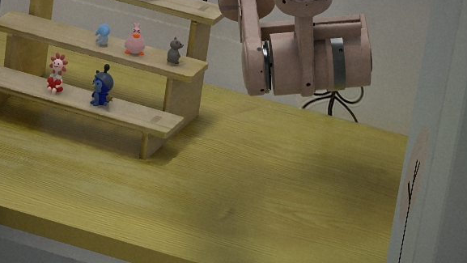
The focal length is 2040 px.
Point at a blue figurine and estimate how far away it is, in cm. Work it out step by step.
Location: (101, 89)
Edges: (100, 105), (104, 64)
Apparent size = √((104 − 100)² + (105 − 64)²) = 41 px
Physical size ≈ 5.4 cm
Depth = focal length × physical size / apparent size = 2040 × 5.4 / 41 = 268.7 cm
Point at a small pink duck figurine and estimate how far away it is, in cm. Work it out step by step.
Location: (137, 43)
Edges: (134, 22), (134, 53)
Apparent size = 53 − 22 = 31 px
Physical size ≈ 4.1 cm
Depth = focal length × physical size / apparent size = 2040 × 4.1 / 31 = 269.8 cm
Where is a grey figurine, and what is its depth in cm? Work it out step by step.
Location: (175, 44)
Edges: (171, 63), (178, 40)
Apparent size = √((178 − 171)² + (63 − 40)²) = 24 px
Physical size ≈ 3.3 cm
Depth = focal length × physical size / apparent size = 2040 × 3.3 / 24 = 280.5 cm
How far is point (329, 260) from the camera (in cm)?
245.3
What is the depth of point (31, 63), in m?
2.84
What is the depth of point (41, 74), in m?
2.89
